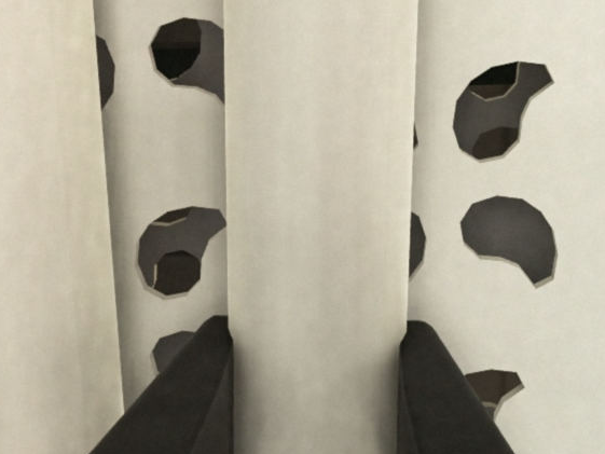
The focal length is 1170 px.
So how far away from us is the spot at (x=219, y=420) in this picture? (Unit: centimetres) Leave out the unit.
9.7
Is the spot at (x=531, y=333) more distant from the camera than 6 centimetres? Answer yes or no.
Yes
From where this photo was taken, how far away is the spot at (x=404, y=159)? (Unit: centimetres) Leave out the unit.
10.1
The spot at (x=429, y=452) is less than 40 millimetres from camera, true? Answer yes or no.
No
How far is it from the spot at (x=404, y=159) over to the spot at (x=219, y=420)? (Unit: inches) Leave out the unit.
1.1
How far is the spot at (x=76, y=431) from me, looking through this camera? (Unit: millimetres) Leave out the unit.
115
